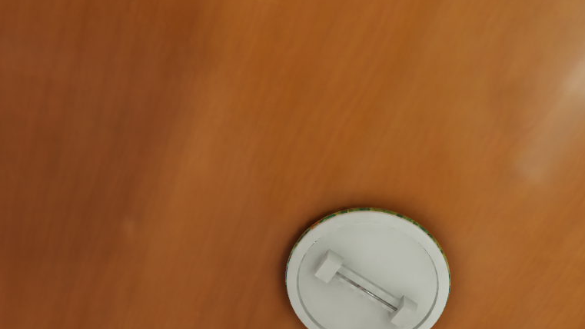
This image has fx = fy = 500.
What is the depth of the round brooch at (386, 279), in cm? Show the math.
Real span ≈ 4.3 cm
Edge pixels: (285, 279), (450, 279)
Apparent span = 450 - 285 = 165 px
Depth = focal length · real span / apparent span = 500 · 4.3 / 165 = 13.0 cm
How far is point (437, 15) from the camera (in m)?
0.11
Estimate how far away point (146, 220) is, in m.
0.13
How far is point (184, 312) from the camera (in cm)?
14.3
